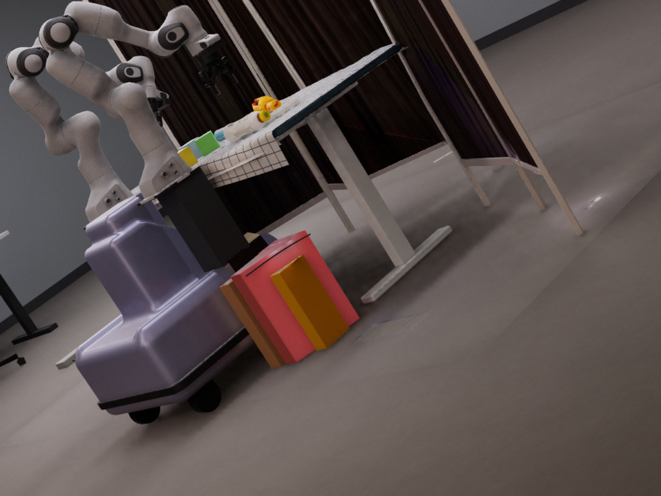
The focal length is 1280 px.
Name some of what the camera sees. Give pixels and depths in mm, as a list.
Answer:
- table (281, 127): 4306 mm
- white drink bottle (232, 136): 4686 mm
- yellow box (303, 287): 4376 mm
- white checkered tablecloth (246, 154): 4413 mm
- green cube (204, 144): 4860 mm

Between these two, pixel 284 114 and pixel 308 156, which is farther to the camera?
pixel 308 156

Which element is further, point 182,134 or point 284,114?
point 182,134

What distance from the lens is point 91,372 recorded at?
4.692m

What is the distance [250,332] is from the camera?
4518 millimetres

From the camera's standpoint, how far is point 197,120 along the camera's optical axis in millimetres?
5785

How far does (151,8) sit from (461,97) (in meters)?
1.808

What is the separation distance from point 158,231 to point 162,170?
0.260 meters

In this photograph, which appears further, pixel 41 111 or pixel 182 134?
pixel 182 134

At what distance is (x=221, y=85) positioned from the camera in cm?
581.8

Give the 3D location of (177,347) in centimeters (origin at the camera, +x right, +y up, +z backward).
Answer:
(-52.3, -34.0, -439.9)

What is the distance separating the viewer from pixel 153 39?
4553 mm

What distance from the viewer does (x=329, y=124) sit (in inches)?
182.56

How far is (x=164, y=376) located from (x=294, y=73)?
1594 millimetres

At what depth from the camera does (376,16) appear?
5.270 meters

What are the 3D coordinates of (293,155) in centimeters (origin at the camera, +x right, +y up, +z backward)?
(-17.1, 42.5, -592.8)

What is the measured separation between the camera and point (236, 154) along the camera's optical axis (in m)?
4.454

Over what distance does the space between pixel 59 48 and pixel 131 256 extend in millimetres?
766
